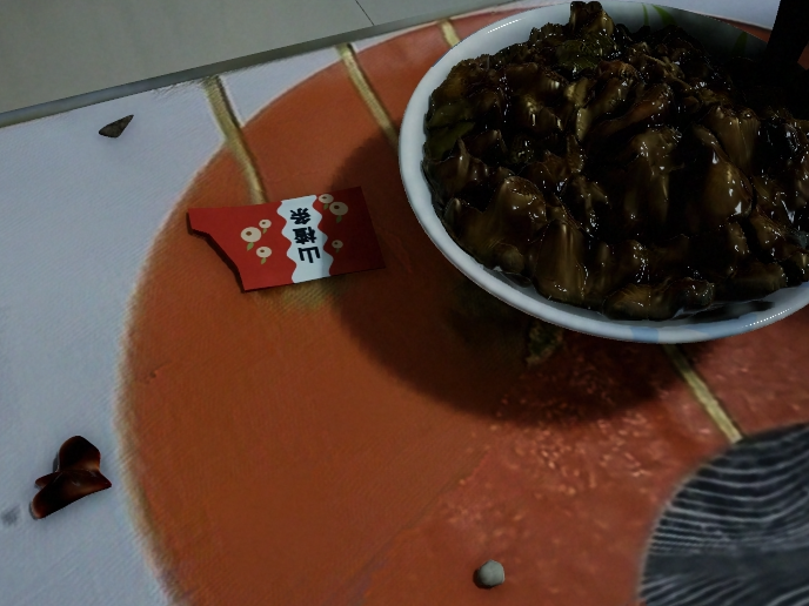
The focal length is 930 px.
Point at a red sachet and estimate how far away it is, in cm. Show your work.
Pixel: (307, 227)
Edges: (219, 250), (373, 230)
Size in the image = sqrt((373 - 219)^2 + (250 - 230)^2) = 155 px
Physical size ≈ 6.8 cm
Distance = focal length * physical size / size in the image = 930 * 6.8 / 155 = 40.8 cm
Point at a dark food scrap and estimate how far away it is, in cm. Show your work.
Pixel: (80, 476)
Edges: (38, 486), (100, 457)
Size in the image = sqrt((100 - 38)^2 + (486 - 457)^2) = 68 px
Physical size ≈ 2.4 cm
Distance = focal length * physical size / size in the image = 930 * 2.4 / 68 = 32.8 cm
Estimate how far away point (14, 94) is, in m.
1.268
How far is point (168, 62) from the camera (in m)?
1.314
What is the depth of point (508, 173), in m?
0.350
